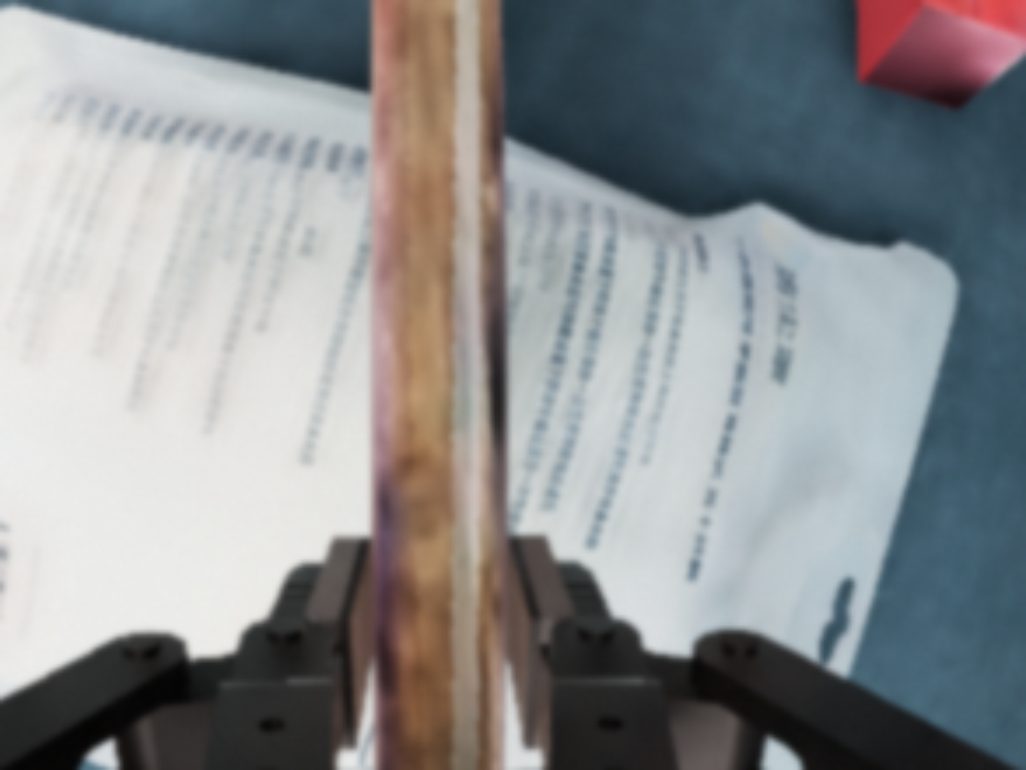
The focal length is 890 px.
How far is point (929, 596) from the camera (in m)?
0.269
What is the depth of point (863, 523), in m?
0.266
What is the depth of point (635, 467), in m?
0.229
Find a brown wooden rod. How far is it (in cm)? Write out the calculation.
Pixel: (449, 43)
Opposite edges: (371, 357), (507, 357)
Span in pixels = 507 - 371 = 136 px
Real span ≈ 2.3 cm
Depth = focal length × real span / span in pixels = 890 × 2.3 / 136 = 15.1 cm
